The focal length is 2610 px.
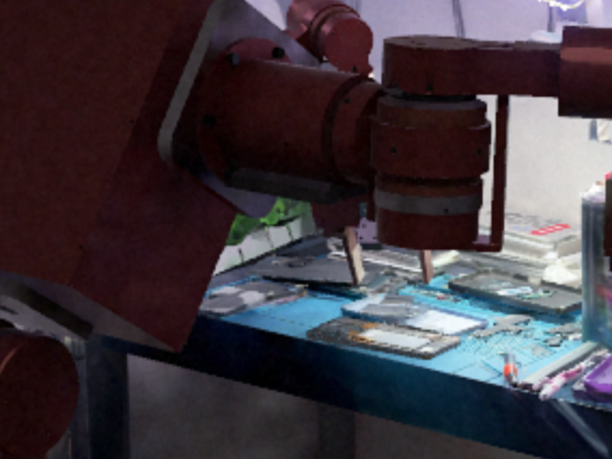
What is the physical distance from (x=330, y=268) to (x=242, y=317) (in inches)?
6.43

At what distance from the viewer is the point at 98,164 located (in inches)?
86.59

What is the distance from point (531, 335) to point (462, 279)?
7.27 inches

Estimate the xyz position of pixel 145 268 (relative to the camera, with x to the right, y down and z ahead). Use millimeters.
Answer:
(-137, 33, 2232)

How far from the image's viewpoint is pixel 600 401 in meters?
2.62

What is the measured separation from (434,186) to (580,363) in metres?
0.69

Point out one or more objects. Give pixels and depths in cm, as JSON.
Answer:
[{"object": "opened phone", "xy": [406, 337], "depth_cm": 281.8}]

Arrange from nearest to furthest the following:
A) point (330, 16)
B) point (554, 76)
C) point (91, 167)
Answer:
point (554, 76)
point (91, 167)
point (330, 16)

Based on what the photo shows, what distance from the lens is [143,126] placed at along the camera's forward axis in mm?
2203

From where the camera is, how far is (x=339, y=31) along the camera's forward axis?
2.75 meters

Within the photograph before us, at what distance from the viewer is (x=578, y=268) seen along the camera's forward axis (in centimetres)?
302.4

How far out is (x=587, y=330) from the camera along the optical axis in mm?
2785

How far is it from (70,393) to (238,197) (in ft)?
0.75

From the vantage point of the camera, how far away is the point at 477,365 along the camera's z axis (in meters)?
2.75

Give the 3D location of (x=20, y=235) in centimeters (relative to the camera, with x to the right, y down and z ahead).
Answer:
(-24.1, 0.6, 221.7)

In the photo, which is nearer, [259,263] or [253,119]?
[253,119]

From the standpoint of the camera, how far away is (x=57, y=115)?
2.25 metres

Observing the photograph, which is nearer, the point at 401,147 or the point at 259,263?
the point at 401,147
